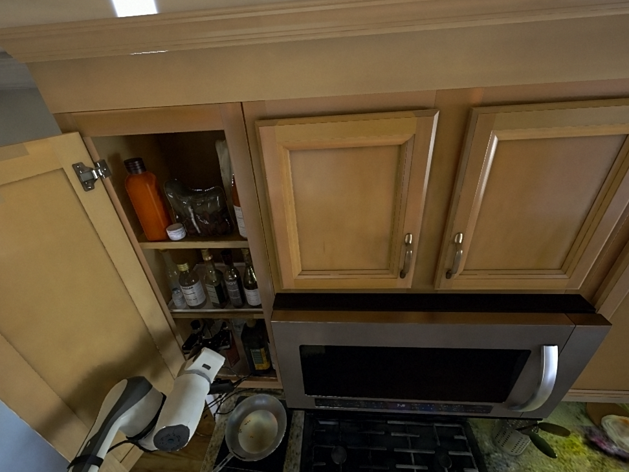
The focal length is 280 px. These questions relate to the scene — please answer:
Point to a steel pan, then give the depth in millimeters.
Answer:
(253, 423), 1274 millimeters

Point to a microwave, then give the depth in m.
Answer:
(315, 351), 0.710 m

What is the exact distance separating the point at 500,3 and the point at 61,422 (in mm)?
1115

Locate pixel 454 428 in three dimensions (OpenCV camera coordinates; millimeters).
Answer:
(641, 883, 1284)

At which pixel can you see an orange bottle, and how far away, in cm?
(145,185), 65.1 cm

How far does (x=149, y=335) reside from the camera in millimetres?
779

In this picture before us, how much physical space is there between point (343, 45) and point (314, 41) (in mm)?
47

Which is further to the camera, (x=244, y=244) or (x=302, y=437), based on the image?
(x=302, y=437)

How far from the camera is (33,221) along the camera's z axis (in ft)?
1.662

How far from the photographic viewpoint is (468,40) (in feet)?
1.449

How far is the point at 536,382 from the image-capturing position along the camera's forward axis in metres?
0.715

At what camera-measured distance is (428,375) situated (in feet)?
2.394

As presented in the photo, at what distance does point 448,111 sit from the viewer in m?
0.495

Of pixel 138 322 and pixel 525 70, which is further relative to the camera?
pixel 138 322

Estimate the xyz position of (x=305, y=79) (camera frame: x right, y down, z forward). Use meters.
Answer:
(-0.017, -0.273, 0.483)

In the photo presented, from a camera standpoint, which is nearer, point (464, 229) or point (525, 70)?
point (525, 70)

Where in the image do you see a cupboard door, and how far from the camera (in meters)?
[317, 180], 0.564 meters

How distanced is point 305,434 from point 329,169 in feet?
4.180

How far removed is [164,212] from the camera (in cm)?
71.3

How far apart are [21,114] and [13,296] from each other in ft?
2.317

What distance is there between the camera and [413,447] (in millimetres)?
1239
